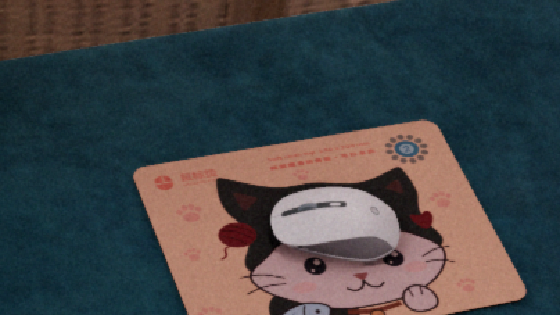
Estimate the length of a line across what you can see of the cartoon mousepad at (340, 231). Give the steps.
Physical size ≈ 25.6 cm
Edge pixels: (167, 266), (480, 204)
Size in the image = √((480 - 167)² + (266 - 204)²) = 319 px
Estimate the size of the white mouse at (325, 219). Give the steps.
Physical size ≈ 9.8 cm
Edge pixels: (273, 209), (399, 234)
Size in the image = √((399 - 273)² + (234 - 209)²) = 128 px
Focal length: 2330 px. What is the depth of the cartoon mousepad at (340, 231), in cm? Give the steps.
Depth = focal length · physical size / size in the image = 2330 · 25.6 / 319 = 187.0 cm
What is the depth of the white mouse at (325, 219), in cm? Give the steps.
Depth = focal length · physical size / size in the image = 2330 · 9.8 / 128 = 178.4 cm
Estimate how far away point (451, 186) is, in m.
1.840
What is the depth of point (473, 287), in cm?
176.8
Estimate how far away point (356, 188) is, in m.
1.824
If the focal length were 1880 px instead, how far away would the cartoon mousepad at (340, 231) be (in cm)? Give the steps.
Depth = focal length · physical size / size in the image = 1880 · 25.6 / 319 = 150.9 cm
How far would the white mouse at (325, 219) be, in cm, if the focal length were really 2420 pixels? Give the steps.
Depth = focal length · physical size / size in the image = 2420 · 9.8 / 128 = 185.3 cm
